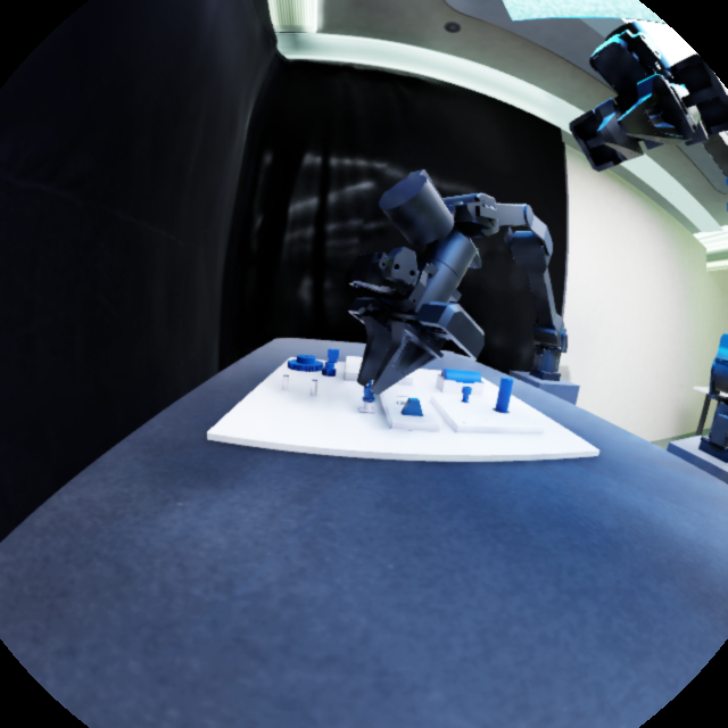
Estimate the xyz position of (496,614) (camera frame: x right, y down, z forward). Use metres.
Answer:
(0.058, 0.109, 0.097)

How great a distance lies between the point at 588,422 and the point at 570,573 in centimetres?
33.6

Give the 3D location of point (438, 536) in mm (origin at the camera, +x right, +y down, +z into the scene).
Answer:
(42, 97, 155)

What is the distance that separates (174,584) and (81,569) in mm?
50

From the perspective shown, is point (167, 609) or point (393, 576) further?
point (393, 576)

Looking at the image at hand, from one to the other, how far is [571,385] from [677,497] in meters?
0.555

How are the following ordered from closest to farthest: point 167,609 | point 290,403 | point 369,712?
1. point 369,712
2. point 167,609
3. point 290,403

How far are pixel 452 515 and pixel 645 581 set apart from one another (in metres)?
0.132

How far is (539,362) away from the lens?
695mm

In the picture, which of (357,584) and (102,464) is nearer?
(357,584)

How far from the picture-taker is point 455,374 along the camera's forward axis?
1.481 ft

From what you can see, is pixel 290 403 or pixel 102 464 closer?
pixel 102 464

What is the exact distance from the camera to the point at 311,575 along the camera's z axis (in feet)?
0.395

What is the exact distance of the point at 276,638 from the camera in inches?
3.26

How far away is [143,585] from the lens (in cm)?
8.8

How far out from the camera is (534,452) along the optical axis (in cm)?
25.7

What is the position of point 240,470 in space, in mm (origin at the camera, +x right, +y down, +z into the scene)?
(-88, 75, 203)

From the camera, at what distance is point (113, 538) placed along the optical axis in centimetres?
10.6

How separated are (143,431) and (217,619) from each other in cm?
20.3

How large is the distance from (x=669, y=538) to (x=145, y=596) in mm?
305

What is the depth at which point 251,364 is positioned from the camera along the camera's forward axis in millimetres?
545

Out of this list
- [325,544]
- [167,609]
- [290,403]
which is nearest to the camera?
[167,609]

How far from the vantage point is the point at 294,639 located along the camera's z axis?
0.274 ft
